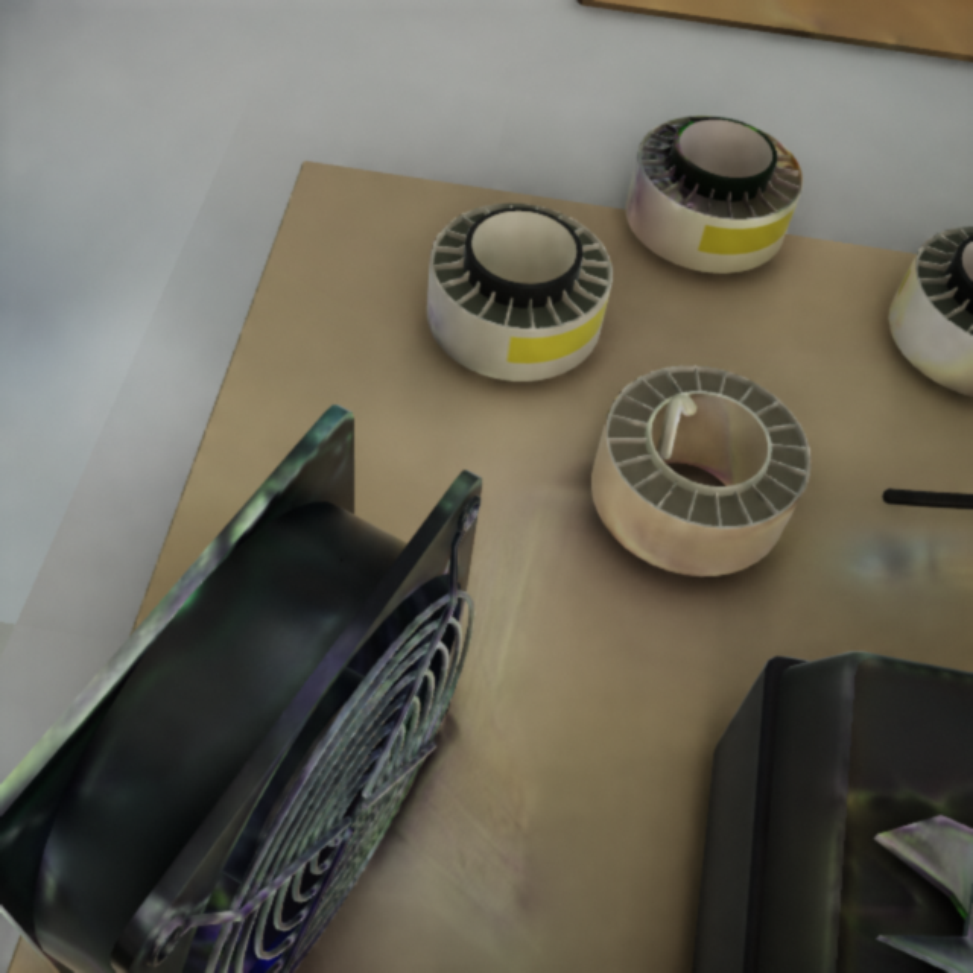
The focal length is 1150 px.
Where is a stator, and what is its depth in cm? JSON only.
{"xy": [503, 283], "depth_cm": 40.4}
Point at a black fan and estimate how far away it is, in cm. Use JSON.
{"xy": [324, 706], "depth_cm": 25.3}
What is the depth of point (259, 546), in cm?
24.0
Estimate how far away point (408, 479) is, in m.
0.399
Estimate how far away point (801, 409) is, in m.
0.434
